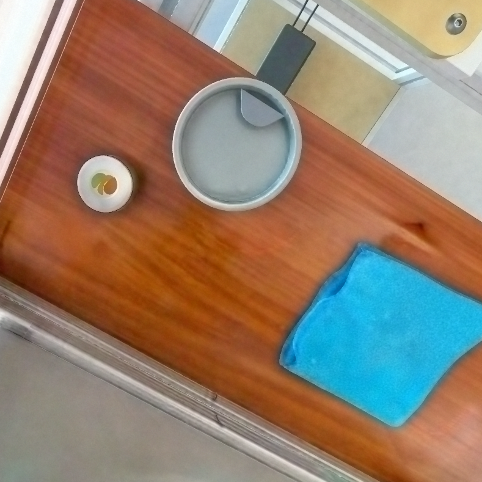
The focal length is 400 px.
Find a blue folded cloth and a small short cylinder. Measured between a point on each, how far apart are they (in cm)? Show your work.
Blue folded cloth: pixel (383, 308), depth ≈ 27.2 cm
Small short cylinder: pixel (118, 187), depth ≈ 23.7 cm
Gap across the image ≈ 19.2 cm
Depth gap = 27.2 − 23.7 = 3.5 cm
Distance = √(gap across the image² + depth gap²) = √(19.2² + 3.5²) = 19.5 cm
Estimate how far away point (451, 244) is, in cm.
26.5
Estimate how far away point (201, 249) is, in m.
0.274
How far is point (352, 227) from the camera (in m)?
0.265
